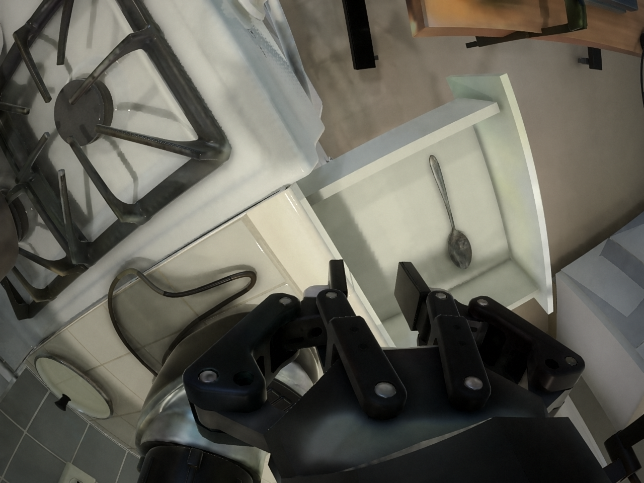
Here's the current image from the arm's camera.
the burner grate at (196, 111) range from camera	22.6 cm
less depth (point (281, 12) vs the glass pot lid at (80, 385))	point (281, 12)
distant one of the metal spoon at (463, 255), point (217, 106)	the metal spoon at (463, 255)
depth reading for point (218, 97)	22.9 cm
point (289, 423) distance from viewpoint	6.9 cm
